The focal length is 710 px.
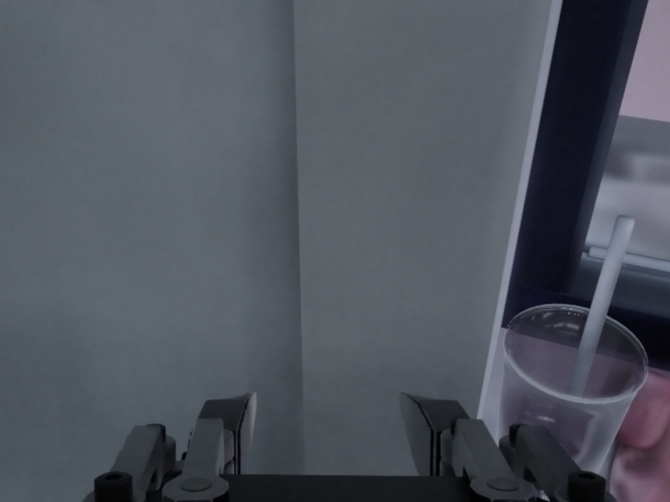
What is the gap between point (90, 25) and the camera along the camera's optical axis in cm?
33.0

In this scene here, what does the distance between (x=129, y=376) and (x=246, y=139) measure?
0.648ft

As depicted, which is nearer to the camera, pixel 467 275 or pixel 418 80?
pixel 418 80

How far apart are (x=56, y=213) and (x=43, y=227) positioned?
1.7 centimetres

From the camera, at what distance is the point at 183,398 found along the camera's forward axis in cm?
44.5

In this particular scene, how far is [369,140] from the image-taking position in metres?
0.270

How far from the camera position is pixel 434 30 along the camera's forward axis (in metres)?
0.238

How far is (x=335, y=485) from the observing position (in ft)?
0.441

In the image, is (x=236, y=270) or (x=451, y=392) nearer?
(x=451, y=392)

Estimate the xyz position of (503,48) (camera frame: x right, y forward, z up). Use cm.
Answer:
(5.6, 23.3, 6.7)

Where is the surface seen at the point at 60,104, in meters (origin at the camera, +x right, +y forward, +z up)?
(-0.140, 0.359, 0.075)

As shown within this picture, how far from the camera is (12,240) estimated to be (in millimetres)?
421

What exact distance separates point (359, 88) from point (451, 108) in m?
0.034

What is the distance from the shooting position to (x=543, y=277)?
599 mm

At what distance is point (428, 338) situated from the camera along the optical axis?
31.3 cm

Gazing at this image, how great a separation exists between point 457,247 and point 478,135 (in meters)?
0.049

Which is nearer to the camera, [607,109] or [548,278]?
[607,109]
